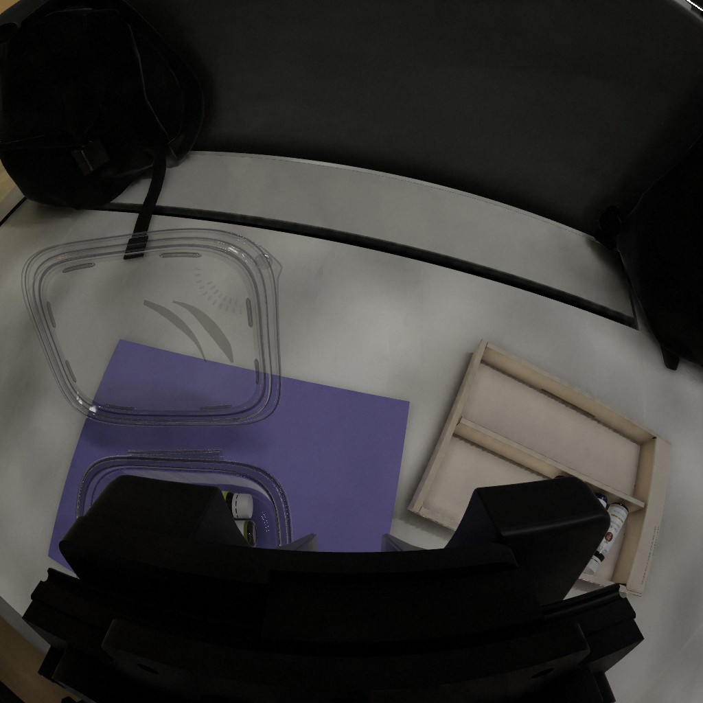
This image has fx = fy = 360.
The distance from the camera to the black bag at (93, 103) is 31.0 centimeters.
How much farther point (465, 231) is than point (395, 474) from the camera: 14.6 centimeters.
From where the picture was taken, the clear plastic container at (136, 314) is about 19.6 centimeters away.
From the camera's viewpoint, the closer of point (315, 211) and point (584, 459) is point (584, 459).
